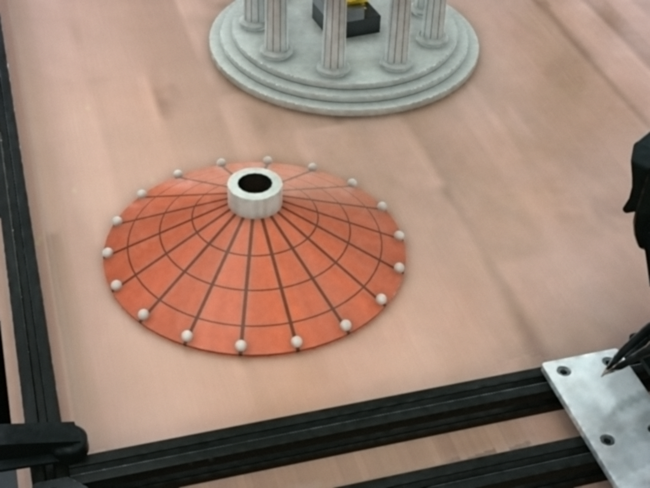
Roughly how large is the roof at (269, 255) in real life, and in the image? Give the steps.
Actual span: about 20.4 cm
Endpoints: (103, 263), (405, 250)
Span in the image = sqrt((405 - 103)^2 + (263 - 250)^2) = 302 px
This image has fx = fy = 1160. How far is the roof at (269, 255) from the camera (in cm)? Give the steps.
Distance = focal length * actual span / span in the image = 1160 * 20.4 / 302 = 78.4 cm
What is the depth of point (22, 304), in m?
0.720
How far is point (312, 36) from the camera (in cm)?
99.5
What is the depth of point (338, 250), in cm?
76.6
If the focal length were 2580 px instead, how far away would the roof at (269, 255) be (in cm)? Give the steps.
Distance = focal length * actual span / span in the image = 2580 * 20.4 / 302 = 174.3 cm
